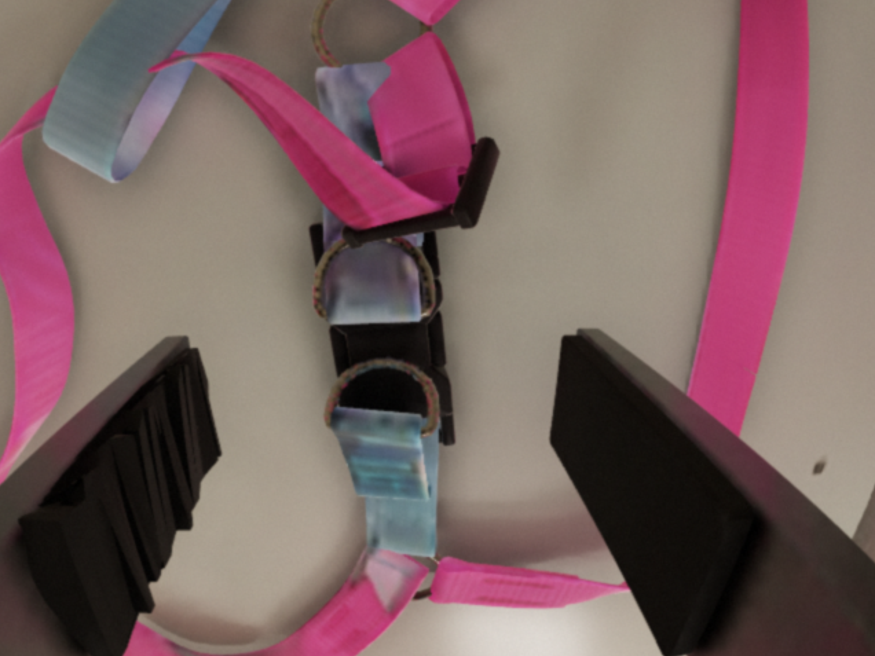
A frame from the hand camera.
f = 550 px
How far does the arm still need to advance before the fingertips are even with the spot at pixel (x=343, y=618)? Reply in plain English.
That'd be 39 mm.
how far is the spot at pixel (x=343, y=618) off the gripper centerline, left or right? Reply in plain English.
Around 10 mm left.
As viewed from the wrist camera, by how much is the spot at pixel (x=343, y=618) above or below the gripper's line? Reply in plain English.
You need 93 mm down.
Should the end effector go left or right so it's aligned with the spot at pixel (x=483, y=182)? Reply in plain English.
right
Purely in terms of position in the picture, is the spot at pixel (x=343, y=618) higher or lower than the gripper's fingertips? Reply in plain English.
In the picture, the spot at pixel (x=343, y=618) appears lower than the gripper's fingertips.
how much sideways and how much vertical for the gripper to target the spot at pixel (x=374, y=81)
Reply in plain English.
1 mm left and 52 mm up should do it.
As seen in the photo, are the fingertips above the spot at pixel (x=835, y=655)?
Yes.
